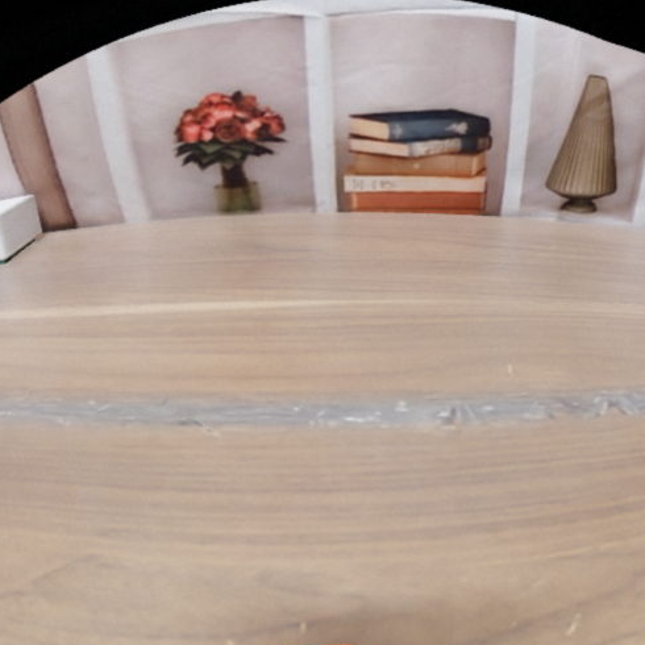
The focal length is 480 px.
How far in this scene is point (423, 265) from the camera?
1.083 ft

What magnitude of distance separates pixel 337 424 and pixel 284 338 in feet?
0.235

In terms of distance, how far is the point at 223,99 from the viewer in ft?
1.218

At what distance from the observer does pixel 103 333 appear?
267 millimetres

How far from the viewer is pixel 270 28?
33.7 centimetres

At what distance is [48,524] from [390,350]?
7.00 inches

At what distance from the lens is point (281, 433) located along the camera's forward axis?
0.635ft

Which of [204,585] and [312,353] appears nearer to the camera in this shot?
[204,585]

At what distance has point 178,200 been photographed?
43.0 cm

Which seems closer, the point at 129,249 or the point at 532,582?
the point at 532,582

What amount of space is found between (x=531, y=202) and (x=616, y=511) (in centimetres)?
34.2

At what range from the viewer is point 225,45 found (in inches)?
13.53

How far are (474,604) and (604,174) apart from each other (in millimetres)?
423

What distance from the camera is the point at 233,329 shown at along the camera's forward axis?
0.264 meters

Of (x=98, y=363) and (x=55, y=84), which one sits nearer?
(x=98, y=363)

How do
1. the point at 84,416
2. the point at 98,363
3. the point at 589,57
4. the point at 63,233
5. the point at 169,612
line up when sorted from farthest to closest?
the point at 63,233, the point at 589,57, the point at 98,363, the point at 84,416, the point at 169,612

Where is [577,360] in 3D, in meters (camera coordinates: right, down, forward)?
(0.135, 0.018, 0.229)

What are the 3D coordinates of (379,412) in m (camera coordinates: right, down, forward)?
(0.024, 0.039, 0.202)

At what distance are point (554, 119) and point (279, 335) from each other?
0.318m

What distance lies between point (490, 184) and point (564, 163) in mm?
77

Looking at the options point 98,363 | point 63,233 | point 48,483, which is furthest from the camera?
point 63,233

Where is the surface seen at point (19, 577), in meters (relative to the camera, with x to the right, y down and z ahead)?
(-0.111, 0.087, 0.131)

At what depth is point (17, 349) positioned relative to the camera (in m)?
0.257
